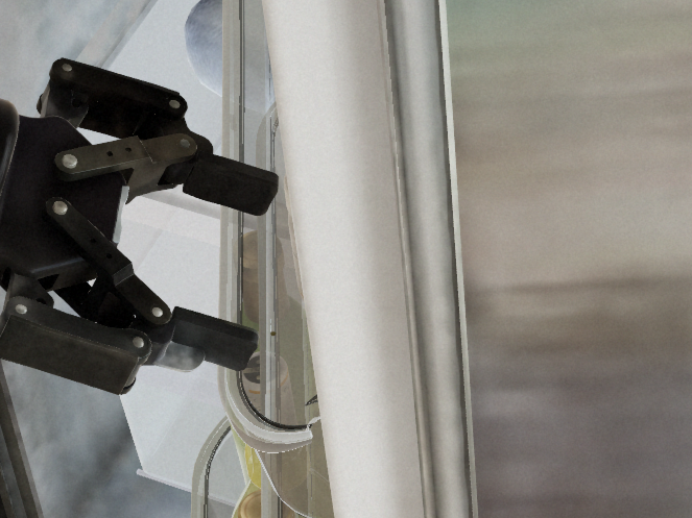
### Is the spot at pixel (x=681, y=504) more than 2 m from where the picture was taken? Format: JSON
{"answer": false}

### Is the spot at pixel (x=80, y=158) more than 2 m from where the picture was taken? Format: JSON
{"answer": false}

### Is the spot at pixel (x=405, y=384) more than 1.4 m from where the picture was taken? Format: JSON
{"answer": false}

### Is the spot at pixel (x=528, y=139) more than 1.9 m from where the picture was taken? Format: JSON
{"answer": false}

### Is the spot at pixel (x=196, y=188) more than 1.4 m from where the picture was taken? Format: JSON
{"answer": false}

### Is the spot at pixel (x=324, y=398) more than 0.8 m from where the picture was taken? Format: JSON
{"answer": true}

